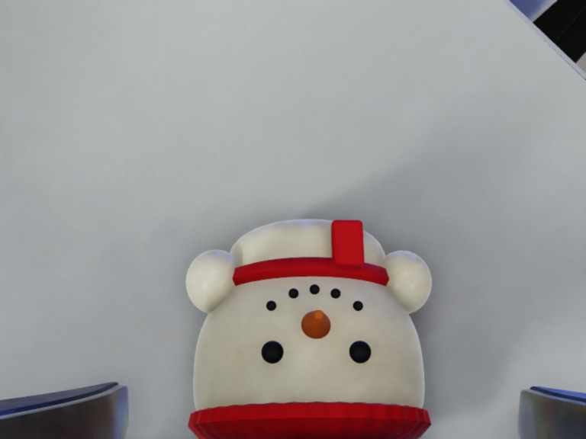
Query: how far is the spot at (96, 271) from the snowman doll seen at (275, 321) in real life
(Unit: cm) Leave out the unit.
Result: 6.6
Query: how far is the spot at (409, 244) from the spot at (95, 367) in real life
(Unit: cm) Leave out the unit.
Result: 8.8
Query: how far is the spot at (77, 261) from the spot at (129, 143) in real life
(Unit: cm) Leave out the unit.
Result: 3.3
